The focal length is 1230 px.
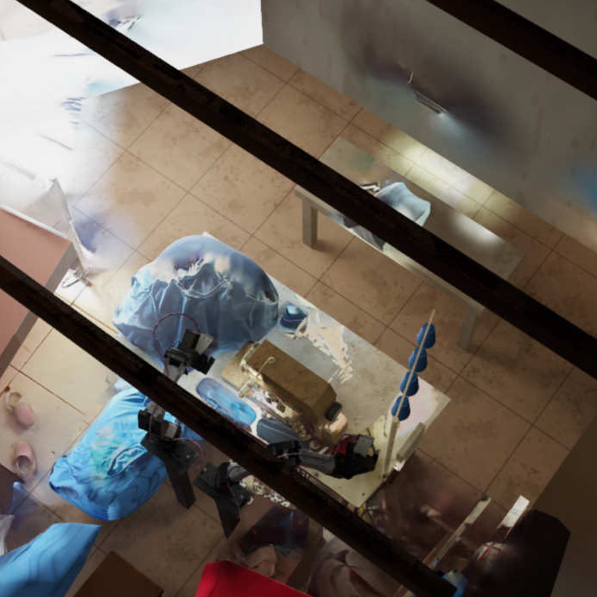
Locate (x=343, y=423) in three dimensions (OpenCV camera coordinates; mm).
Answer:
(168, 469, 4585)

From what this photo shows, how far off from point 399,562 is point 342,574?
77.13 inches

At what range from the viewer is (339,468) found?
4418mm

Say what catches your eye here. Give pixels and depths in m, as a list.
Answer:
- brown sewing machine (257, 365): 4.451 m

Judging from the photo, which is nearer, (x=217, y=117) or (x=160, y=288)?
(x=217, y=117)

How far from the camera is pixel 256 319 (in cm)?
471.7

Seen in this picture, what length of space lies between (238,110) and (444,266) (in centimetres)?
70.0

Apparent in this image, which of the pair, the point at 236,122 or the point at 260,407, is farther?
the point at 260,407

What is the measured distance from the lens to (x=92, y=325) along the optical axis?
3026 mm

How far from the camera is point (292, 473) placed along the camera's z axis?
2.892 m

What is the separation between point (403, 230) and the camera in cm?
310.1

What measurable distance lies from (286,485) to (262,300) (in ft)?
5.901

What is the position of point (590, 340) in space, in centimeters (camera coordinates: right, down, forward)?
(71.4, 10.4, 300.0)

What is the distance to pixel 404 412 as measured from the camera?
13.530 ft

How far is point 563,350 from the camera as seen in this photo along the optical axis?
301.5 centimetres

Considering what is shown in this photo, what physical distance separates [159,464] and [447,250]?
2.285 metres

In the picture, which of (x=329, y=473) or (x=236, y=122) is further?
(x=329, y=473)

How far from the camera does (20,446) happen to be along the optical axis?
544.5 centimetres
